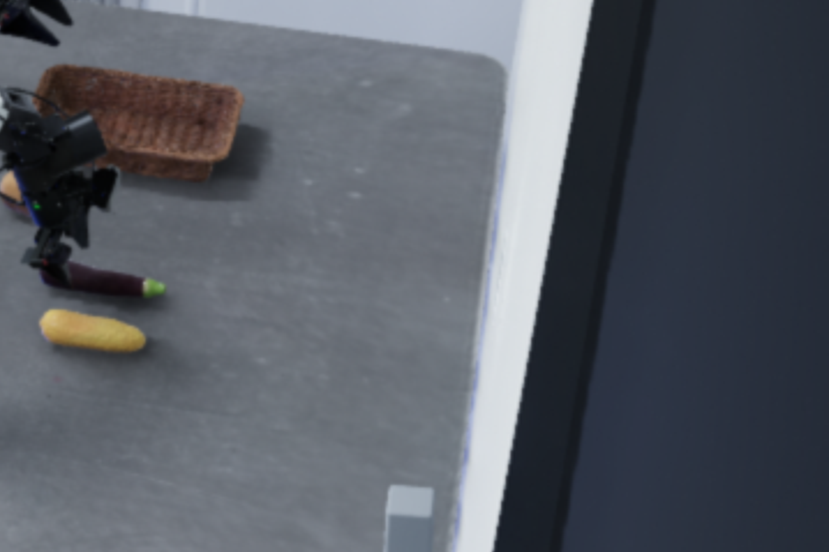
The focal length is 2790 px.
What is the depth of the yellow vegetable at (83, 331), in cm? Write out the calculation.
Real span: about 13.7 cm
Edge pixels: (39, 323), (145, 343)
Apparent span = sqrt((145 - 39)^2 + (343 - 323)^2) = 108 px
Distance = focal length * real span / apparent span = 2790 * 13.7 / 108 = 353.9 cm
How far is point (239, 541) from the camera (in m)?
3.294
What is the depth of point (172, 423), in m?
3.462
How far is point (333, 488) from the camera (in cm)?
338.6
